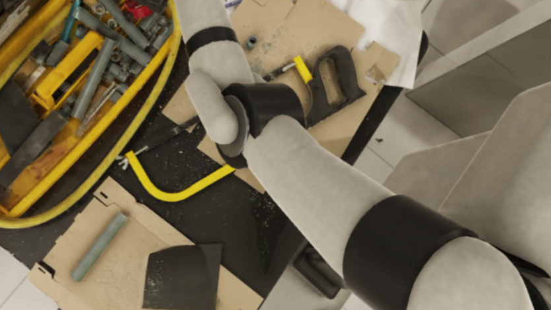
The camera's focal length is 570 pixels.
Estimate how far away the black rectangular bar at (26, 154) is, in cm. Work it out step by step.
True size ≈ 13.5 cm
Endpoints: (0, 184), (60, 115)
Apparent size = √((60 - 0)² + (184 - 115)²) = 91 px
Distance = focal length × true size / apparent size = 570 × 13.5 / 91 = 84.6 cm
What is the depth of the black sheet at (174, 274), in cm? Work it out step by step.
True size ≈ 11.6 cm
Endpoints: (146, 273), (218, 278)
Apparent size = √((218 - 146)² + (278 - 273)²) = 72 px
Distance = focal length × true size / apparent size = 570 × 11.6 / 72 = 91.8 cm
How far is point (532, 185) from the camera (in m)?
0.45
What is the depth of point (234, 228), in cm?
94.0
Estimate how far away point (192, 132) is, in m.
0.97
